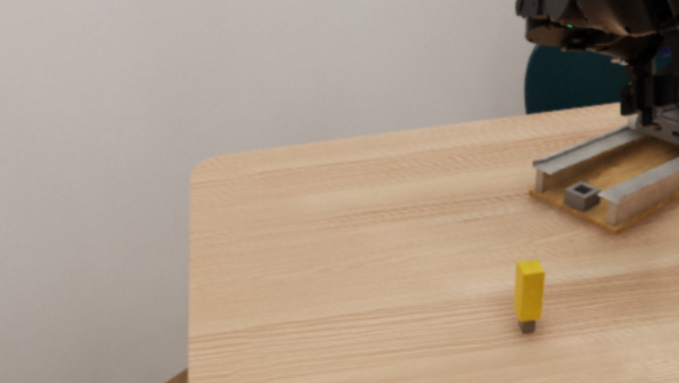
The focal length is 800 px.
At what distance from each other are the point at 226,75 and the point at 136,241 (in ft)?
1.276

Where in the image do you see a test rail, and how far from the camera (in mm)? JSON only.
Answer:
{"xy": [613, 189], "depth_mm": 872}

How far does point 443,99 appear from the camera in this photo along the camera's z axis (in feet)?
7.531

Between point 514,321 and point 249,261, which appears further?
point 249,261

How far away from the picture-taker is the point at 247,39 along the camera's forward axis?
168.2cm

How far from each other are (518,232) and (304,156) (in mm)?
322

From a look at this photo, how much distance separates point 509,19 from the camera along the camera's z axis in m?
2.433

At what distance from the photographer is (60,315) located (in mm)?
1531

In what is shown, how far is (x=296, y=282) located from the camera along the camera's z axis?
82.9 centimetres

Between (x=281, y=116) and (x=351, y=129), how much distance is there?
261 millimetres

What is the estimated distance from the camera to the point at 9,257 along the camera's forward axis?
1.413m

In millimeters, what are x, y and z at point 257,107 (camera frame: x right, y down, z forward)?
(-181, -184, 1760)

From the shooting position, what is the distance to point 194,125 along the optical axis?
1643 millimetres

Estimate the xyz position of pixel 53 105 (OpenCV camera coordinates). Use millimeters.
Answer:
(-499, -149, 1392)

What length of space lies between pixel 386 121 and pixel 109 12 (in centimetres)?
89.2

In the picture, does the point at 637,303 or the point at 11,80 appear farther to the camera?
the point at 11,80

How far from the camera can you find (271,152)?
109.3cm

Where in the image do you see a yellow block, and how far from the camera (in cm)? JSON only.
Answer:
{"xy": [526, 321], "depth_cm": 72.4}

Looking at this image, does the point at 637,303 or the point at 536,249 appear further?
the point at 536,249
